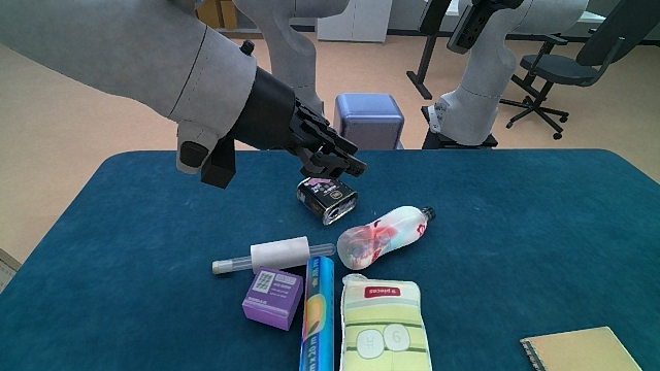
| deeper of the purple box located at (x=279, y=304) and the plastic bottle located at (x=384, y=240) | the plastic bottle |
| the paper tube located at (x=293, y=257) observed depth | 46.9 cm |
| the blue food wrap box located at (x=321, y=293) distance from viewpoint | 42.0 cm |
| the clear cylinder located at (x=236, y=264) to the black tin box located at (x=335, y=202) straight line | 21.0 cm |
